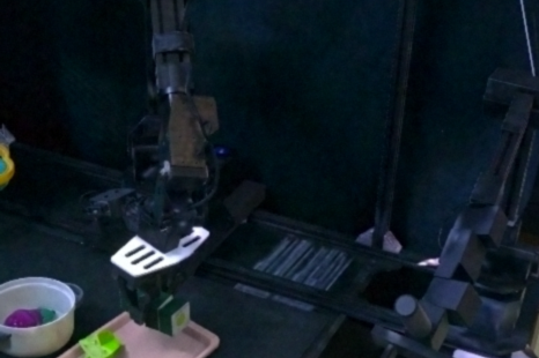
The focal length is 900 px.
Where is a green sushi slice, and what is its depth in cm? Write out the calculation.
Pixel: (165, 297)
Edge pixels: (150, 327), (165, 293)
Size in the image = sqrt((165 - 150)^2 + (327 - 293)^2) = 37 px
Actual size: about 4.9 cm
Depth = focal length * actual size / size in the image = 900 * 4.9 / 37 = 119.2 cm
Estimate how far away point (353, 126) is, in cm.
142.0
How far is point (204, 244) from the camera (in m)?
1.209
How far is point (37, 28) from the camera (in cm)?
151.8
